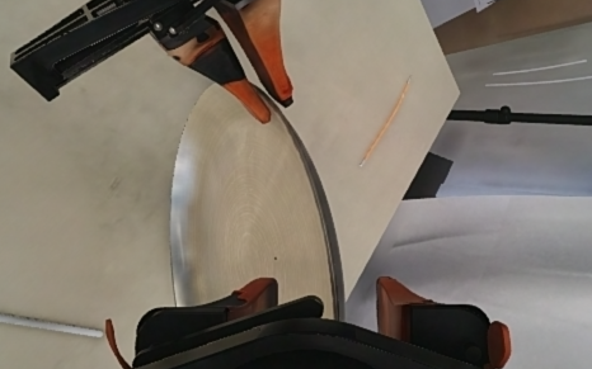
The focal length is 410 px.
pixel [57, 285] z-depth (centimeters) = 39.0
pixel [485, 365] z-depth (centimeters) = 11.1
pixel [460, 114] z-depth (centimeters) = 84.7
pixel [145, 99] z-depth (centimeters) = 41.8
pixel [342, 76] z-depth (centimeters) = 58.6
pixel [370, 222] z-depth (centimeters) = 65.2
